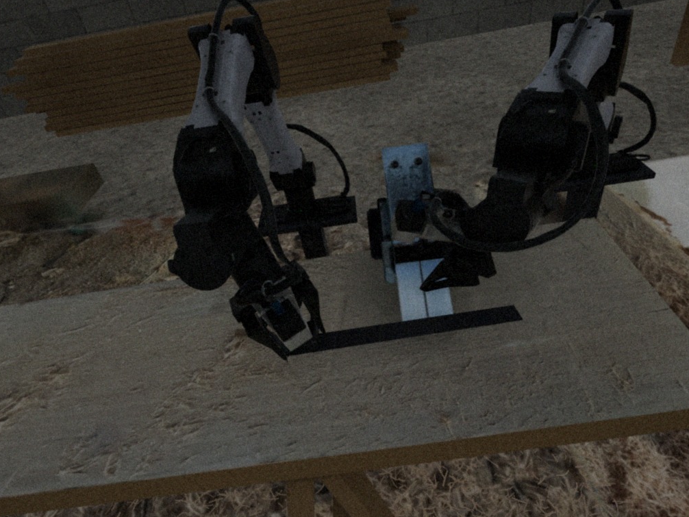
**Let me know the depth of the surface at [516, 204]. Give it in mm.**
417

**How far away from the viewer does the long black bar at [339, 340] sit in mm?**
573

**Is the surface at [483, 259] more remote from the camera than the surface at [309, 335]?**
yes

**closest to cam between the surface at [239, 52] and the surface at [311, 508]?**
surface at [239, 52]

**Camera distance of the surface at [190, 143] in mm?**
469

